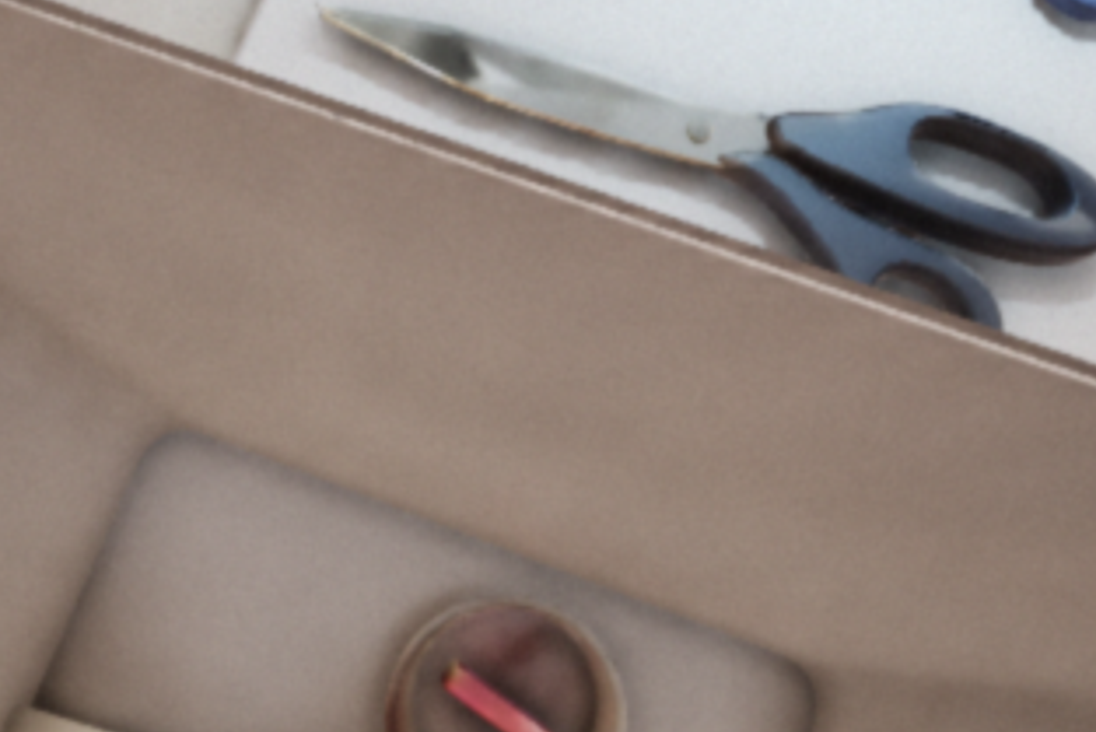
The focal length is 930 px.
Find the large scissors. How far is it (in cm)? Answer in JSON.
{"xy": [845, 169], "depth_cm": 27.0}
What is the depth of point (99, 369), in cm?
22.9
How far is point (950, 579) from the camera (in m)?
0.126
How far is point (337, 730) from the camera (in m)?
0.267
